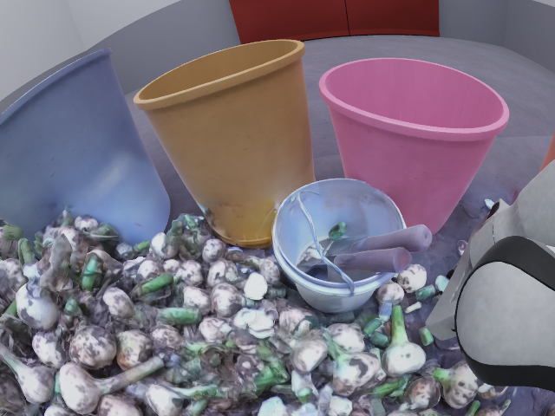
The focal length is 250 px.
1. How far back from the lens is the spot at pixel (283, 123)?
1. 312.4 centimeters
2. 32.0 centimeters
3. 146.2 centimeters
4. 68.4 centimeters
2
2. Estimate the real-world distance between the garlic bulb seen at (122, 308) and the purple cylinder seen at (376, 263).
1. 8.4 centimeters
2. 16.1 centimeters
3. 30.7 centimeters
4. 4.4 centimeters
3
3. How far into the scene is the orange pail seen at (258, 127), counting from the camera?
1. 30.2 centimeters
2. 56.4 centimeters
1
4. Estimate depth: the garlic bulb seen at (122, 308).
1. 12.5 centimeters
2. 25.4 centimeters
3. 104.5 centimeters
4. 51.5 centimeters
2
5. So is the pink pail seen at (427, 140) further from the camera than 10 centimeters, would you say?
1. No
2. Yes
2
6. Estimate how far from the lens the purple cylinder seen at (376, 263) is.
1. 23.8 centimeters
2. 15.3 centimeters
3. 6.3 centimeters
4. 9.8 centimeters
1
